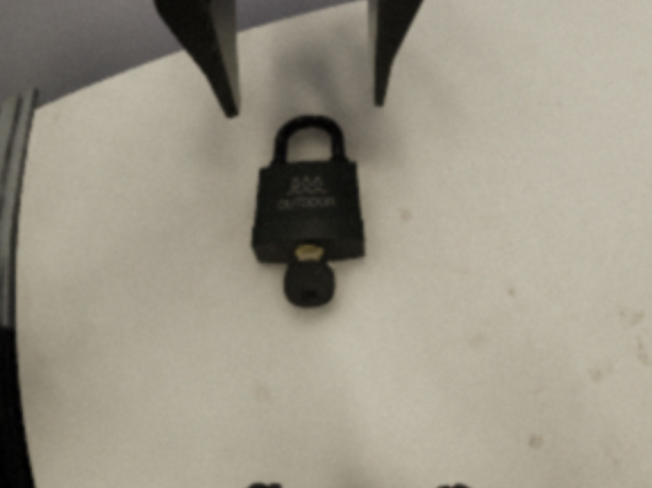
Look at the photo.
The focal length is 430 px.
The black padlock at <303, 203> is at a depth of 216 mm.
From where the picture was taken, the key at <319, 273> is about 207 mm away.
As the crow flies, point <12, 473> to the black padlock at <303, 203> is 225 mm.
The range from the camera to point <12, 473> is 172 mm.
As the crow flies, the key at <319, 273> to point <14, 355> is 192 mm.
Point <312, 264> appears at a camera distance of 209 mm.
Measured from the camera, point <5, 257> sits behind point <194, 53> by 52 mm.
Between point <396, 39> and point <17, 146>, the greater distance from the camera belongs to point <17, 146>.
